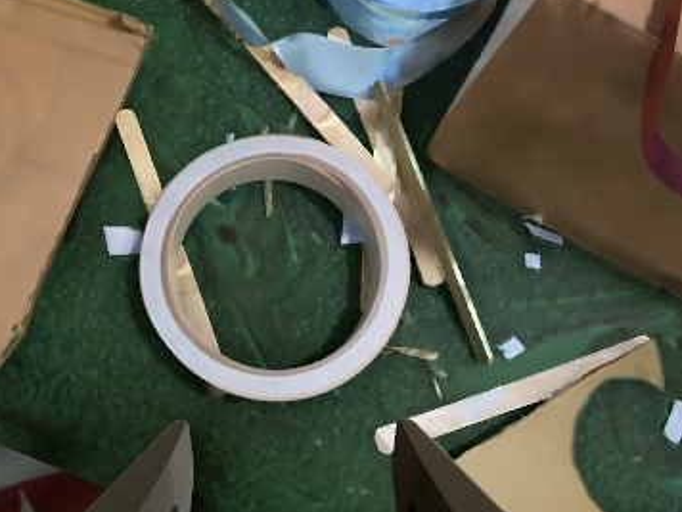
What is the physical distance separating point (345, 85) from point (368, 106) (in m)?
0.013

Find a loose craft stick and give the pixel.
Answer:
[424, 254]

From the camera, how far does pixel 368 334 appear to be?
0.641ft

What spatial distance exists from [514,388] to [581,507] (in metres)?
0.046

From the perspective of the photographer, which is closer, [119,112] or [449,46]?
[119,112]

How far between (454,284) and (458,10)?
0.384 feet

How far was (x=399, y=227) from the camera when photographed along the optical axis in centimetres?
20.7

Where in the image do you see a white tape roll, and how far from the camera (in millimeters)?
[315, 163], 208 millimeters

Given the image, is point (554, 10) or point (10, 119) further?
point (10, 119)

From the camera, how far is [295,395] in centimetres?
18.6

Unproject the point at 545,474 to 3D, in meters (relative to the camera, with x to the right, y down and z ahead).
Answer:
(0.074, 0.080, 0.204)

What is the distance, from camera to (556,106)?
0.594ft

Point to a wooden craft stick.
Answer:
(410,165)

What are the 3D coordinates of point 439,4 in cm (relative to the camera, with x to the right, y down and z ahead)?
(4.0, -10.5, 23.8)

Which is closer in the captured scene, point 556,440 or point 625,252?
point 556,440

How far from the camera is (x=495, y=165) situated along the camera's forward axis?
0.223m

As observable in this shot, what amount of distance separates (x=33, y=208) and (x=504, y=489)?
0.667 ft

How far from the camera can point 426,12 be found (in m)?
0.236

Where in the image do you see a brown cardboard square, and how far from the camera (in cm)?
[2, 114], 20.6 cm

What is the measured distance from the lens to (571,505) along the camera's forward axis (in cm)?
20.3

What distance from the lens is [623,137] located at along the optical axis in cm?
18.0
